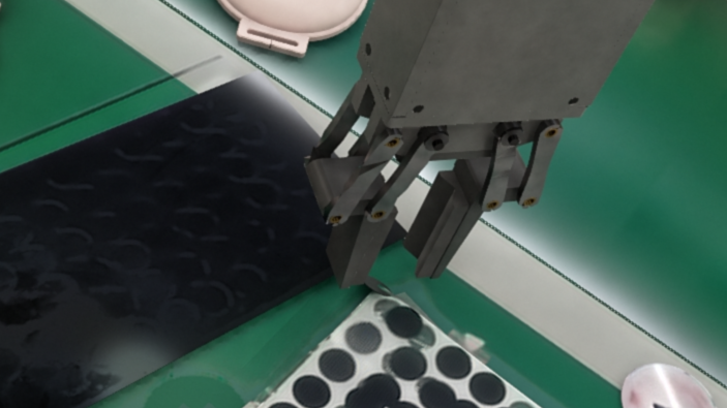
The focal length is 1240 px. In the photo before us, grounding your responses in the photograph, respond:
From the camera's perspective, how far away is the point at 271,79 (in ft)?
2.220

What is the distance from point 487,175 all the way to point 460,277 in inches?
3.95

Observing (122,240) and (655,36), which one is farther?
(655,36)

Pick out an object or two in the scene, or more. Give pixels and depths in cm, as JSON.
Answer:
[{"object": "black sheet", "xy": [61, 306], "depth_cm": 55.0}]

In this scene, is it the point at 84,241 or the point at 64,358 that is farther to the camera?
the point at 84,241

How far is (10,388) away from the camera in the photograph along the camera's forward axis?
51.9 centimetres

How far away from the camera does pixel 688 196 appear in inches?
27.70

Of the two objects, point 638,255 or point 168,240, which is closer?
point 168,240

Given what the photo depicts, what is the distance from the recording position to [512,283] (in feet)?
2.053

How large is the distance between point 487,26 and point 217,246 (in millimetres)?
206

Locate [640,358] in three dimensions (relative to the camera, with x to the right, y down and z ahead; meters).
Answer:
(0.138, 0.077, 0.615)

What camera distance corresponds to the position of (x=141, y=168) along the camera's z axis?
2.001 feet

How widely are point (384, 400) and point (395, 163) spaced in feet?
0.489

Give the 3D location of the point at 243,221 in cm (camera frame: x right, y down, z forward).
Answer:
(-5.8, 0.9, 60.4)

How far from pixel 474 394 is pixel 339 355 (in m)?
0.065

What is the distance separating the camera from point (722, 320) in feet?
2.132

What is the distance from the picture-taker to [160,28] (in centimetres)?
68.1

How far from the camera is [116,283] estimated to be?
564 mm
